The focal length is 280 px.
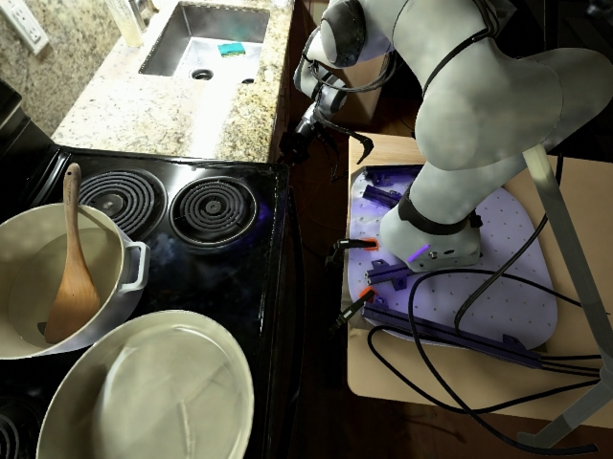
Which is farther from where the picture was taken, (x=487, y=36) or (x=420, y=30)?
(x=420, y=30)

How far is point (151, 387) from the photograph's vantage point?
0.450 m

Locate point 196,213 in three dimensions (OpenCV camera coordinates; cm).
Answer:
(-24.2, -3.5, 61.3)

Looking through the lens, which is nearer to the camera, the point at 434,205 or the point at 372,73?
the point at 434,205

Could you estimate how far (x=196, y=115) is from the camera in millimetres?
854

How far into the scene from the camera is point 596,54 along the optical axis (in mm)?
323

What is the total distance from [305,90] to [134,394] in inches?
35.07

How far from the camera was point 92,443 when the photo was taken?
412 mm

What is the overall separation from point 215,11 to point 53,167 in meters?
1.015

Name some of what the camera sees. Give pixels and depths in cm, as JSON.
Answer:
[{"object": "wooden spatula", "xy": [76, 272], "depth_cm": 48.9}]

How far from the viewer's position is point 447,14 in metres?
0.343

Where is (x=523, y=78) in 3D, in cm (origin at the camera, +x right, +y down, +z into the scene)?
(22.4, -15.6, 28.7)

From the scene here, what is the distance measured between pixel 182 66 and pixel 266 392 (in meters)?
1.318

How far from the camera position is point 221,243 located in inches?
23.26

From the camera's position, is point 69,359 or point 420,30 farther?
point 69,359

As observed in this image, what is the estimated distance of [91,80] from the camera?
90.0 centimetres

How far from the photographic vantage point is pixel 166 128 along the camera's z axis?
0.819m

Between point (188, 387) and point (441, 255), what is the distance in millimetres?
541
